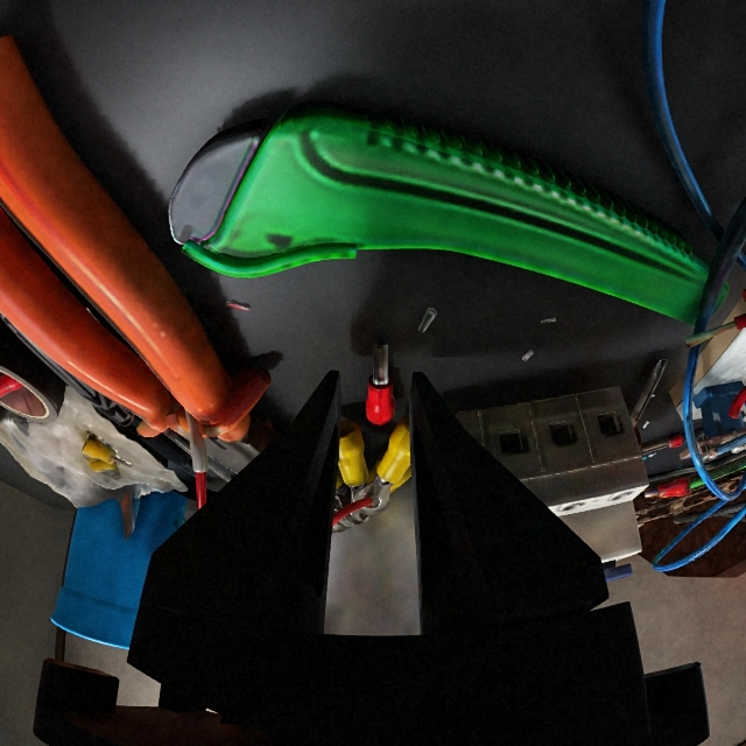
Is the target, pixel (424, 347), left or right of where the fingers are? right
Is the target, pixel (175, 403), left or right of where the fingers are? left
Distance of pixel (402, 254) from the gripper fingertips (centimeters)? 4.1 centimetres
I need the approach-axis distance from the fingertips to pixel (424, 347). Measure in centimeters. 1.3 centimetres
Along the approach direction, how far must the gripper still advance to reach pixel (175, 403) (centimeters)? 0.5 centimetres
